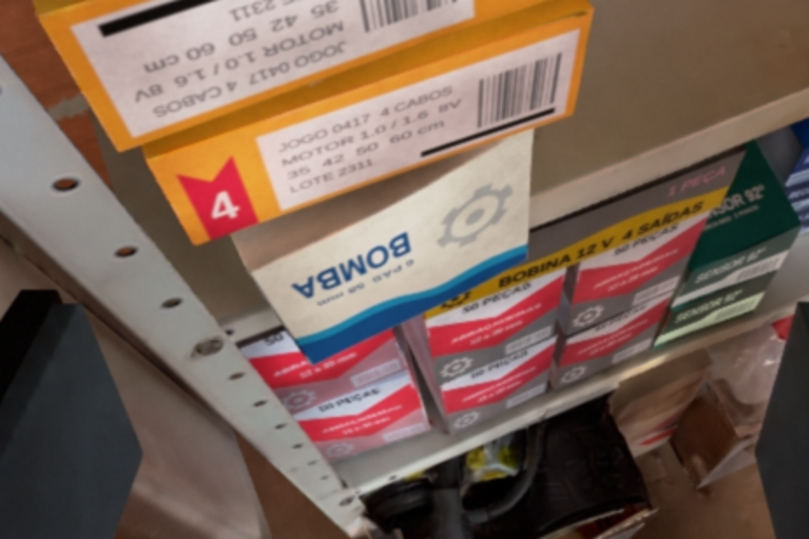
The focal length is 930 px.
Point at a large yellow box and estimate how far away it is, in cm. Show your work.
Location: (448, 102)
Opposite edges: (170, 206), (588, 33)
Apparent span = sqrt((588 - 170)**2 + (206 - 33)**2) = 452 px
True span ~ 13.9 cm
Depth = focal length * true span / apparent span = 930 * 13.9 / 452 = 28.6 cm
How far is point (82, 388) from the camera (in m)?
0.11
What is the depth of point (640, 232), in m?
0.56
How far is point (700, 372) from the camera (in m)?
0.92
